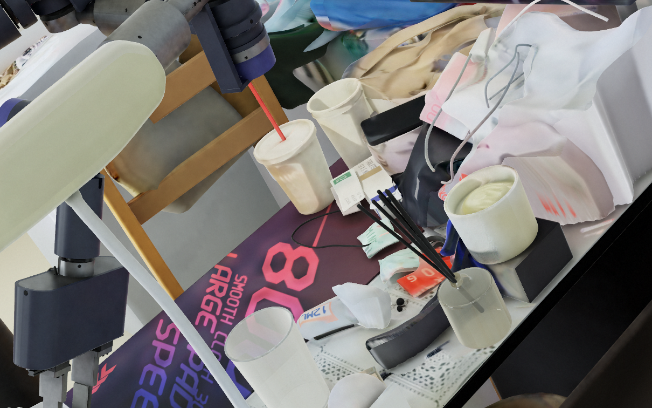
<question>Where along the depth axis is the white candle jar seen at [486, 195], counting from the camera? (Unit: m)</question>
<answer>~1.17 metres</answer>
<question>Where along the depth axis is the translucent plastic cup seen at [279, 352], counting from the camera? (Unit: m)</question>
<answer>~1.13 metres</answer>
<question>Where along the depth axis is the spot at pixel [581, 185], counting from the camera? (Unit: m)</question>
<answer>~1.22 metres</answer>
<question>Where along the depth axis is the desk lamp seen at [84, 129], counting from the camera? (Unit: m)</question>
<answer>~0.89 metres</answer>
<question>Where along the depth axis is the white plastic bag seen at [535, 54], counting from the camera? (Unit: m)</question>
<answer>~1.28 metres</answer>
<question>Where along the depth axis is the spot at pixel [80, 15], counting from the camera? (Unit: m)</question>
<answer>~1.56 metres</answer>
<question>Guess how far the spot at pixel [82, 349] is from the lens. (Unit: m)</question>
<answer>~1.08 metres</answer>
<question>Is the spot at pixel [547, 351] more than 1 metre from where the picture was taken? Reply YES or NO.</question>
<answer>YES</answer>
